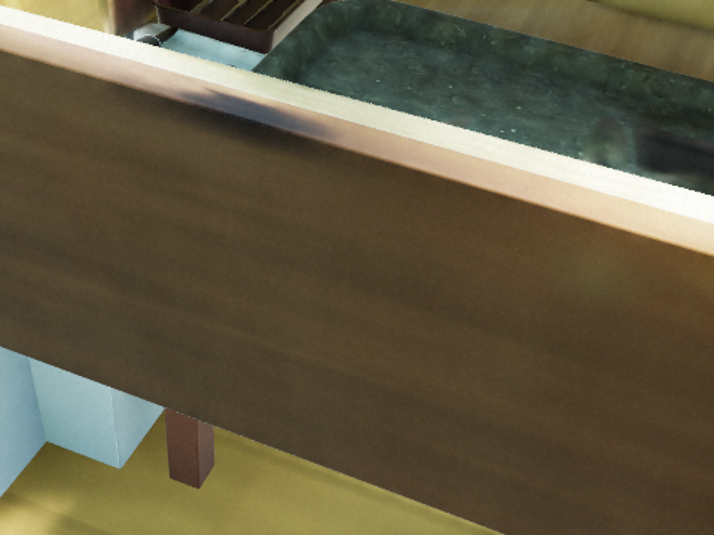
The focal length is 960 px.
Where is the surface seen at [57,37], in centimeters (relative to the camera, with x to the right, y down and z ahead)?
(-12.0, -9.2, 38.5)

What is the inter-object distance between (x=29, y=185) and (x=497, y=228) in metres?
0.202

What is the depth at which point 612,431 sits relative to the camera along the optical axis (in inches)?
14.27

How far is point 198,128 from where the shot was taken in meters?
0.347

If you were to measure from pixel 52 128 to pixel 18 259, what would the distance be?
87 millimetres

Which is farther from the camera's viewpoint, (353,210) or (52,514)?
(52,514)

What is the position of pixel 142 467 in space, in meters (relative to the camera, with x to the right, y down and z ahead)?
(-0.278, 0.259, 1.244)

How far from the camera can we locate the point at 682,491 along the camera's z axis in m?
0.368

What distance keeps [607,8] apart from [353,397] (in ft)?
1.632

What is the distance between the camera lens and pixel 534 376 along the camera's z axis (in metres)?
0.360

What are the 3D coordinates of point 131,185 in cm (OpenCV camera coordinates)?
(-8.9, -3.3, 37.9)

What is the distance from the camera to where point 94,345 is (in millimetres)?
458

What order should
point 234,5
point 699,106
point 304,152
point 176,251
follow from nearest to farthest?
point 304,152 → point 176,251 → point 699,106 → point 234,5

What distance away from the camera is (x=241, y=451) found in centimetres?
127.7

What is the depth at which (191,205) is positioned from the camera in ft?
1.225

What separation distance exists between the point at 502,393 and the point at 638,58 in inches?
16.96

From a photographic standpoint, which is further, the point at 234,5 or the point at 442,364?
the point at 234,5

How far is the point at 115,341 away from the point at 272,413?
8.2 centimetres

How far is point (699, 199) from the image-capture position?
333 millimetres

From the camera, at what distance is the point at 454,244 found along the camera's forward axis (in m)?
0.335

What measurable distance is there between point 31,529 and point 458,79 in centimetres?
81.4

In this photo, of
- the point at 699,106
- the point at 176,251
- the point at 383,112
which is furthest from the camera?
the point at 699,106
